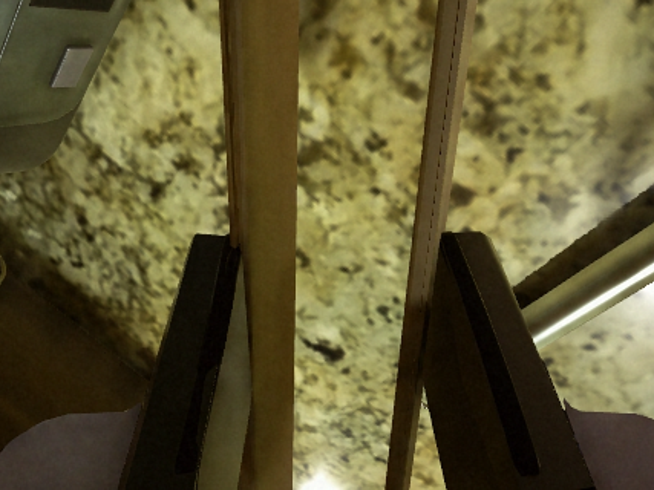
Looking at this photo, what's the depth of the spot at pixel 42,322? A rough figure will do.
13 inches
Say whether the spot at pixel 345,291 sits closer to the lens than the metal utensil at 651,245 does.
No
camera distance: the spot at pixel 328,167 less than the spot at pixel 121,352?
Yes
Distance from camera: which is greater, the spot at pixel 369,372 or the spot at pixel 190,88?
The spot at pixel 369,372
